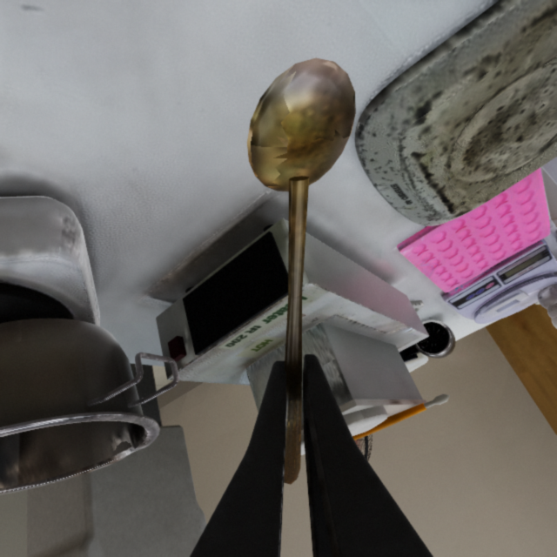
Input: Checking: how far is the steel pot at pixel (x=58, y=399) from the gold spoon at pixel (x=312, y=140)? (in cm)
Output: 17.9 cm
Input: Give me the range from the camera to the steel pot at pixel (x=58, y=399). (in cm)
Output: 18.4 cm
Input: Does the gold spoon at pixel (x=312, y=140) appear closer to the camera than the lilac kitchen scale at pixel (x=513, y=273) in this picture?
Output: yes
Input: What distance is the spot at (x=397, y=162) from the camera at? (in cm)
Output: 27.0 cm
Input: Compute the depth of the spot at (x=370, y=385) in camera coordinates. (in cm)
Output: 31.2 cm
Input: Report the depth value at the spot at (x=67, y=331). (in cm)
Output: 21.2 cm
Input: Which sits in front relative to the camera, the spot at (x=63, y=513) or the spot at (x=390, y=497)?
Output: the spot at (x=390, y=497)
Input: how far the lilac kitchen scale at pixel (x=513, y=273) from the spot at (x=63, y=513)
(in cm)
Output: 66.1 cm
